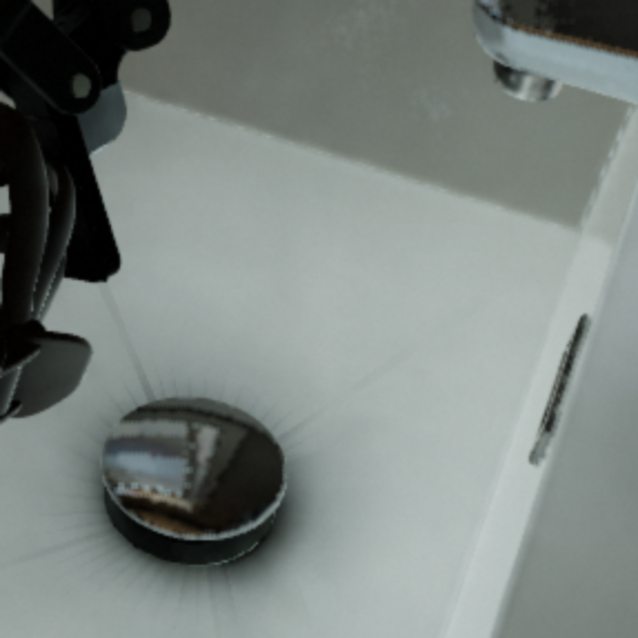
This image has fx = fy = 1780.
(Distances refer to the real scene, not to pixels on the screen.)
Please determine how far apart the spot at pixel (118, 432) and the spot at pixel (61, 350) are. About 26.5 cm
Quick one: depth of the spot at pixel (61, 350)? About 35.9 cm
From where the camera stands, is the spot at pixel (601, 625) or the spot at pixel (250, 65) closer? The spot at pixel (601, 625)
